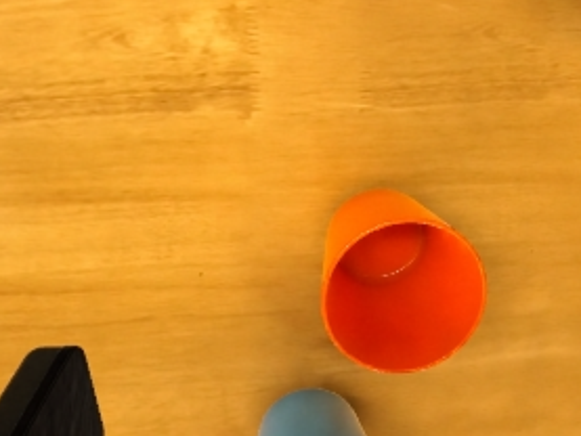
In camera coordinates, the orange cup seen at x=399, y=269 has a depth of 43.0cm.
The surface at x=397, y=265 appears at a camera distance of 43.0cm.
From the viewpoint of this photo, the surface at x=431, y=338 is 37.3cm away.
The surface at x=556, y=219 is at a depth of 42.9cm.
The direct distance between the surface at x=118, y=183 and the orange cup seen at x=399, y=269 works out to 15.7cm.
